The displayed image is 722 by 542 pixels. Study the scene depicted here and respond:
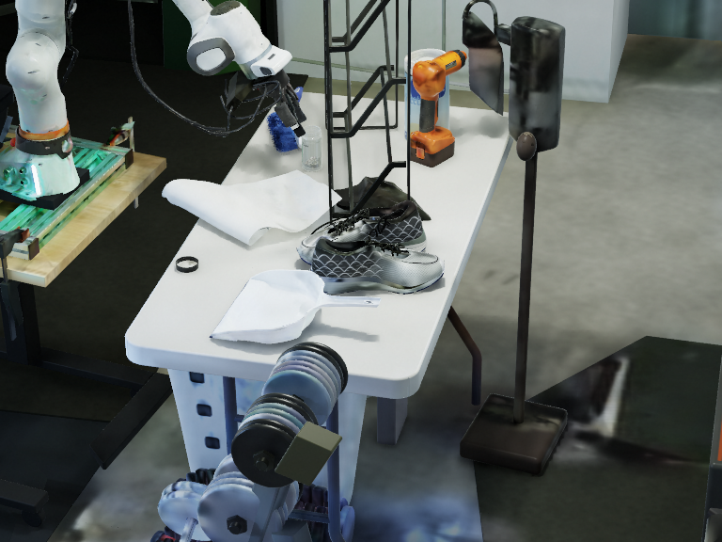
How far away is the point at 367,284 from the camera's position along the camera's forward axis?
151.42 inches

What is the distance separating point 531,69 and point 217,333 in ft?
3.551

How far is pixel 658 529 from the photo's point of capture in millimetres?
4509

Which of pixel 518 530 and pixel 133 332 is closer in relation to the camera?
pixel 133 332

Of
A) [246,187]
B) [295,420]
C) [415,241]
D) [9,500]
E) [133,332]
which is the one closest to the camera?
[295,420]

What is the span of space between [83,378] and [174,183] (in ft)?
3.667

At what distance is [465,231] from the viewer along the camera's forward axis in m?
4.070

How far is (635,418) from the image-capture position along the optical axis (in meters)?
4.905

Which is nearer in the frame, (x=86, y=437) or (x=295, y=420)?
(x=295, y=420)

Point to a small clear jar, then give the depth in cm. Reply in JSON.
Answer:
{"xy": [315, 163], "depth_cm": 431.0}

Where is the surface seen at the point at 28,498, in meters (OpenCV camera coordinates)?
(-0.819, 0.560, 4.508)

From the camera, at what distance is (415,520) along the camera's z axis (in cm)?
456.4

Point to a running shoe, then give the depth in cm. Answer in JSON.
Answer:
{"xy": [359, 274], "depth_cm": 383.8}

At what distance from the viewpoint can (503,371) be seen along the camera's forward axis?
512.2cm

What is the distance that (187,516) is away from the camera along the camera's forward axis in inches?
149.77

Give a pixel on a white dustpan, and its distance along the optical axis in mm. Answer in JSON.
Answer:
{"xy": [280, 297], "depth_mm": 3830}

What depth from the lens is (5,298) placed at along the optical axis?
4.185 metres

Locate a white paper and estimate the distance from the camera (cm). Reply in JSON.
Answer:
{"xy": [300, 198], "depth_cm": 416.6}

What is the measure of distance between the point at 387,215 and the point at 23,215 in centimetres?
93.1

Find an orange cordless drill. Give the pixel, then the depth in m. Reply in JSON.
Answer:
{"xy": [431, 74], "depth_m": 4.214}

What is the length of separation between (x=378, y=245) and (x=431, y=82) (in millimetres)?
569

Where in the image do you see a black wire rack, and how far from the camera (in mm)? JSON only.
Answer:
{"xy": [389, 84], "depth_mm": 3882}

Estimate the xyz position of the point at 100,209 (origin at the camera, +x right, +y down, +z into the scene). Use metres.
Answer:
(-0.626, -0.148, 4.393)
